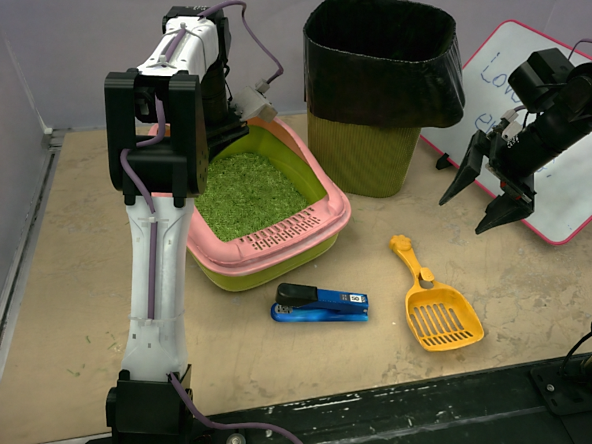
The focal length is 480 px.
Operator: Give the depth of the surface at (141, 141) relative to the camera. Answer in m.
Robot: 0.49 m
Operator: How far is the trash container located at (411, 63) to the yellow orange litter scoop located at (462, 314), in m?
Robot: 0.40 m
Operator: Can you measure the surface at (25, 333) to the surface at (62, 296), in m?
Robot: 0.08 m
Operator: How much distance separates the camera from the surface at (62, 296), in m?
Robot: 0.77 m
